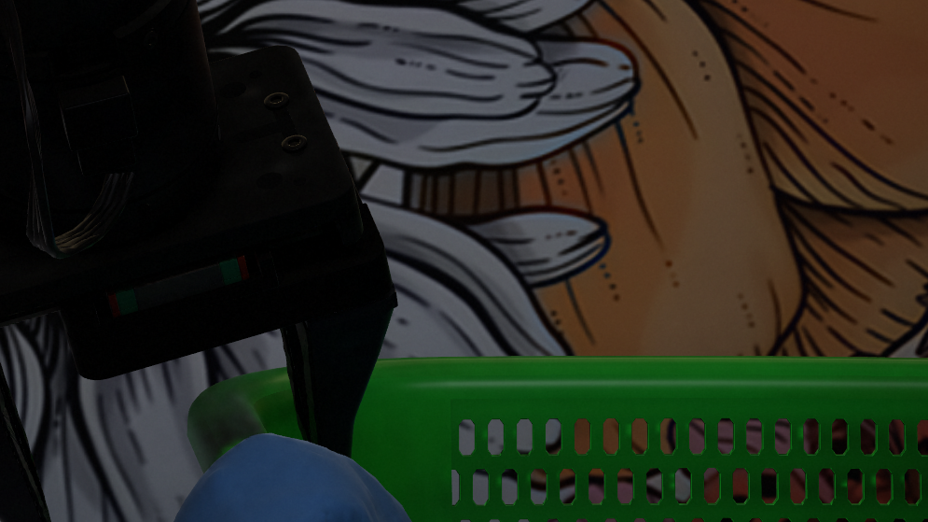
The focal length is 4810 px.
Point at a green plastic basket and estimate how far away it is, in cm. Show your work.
Pixel: (564, 388)
Opposite edges: (639, 355), (639, 518)
Size in the image = 518 - 355 = 163 px
Physical size ≈ 4.1 cm
Distance = focal length * physical size / size in the image = 4810 * 4.1 / 163 = 121.0 cm
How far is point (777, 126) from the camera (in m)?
1.428
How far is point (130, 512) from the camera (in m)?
1.415
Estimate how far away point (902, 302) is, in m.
1.437
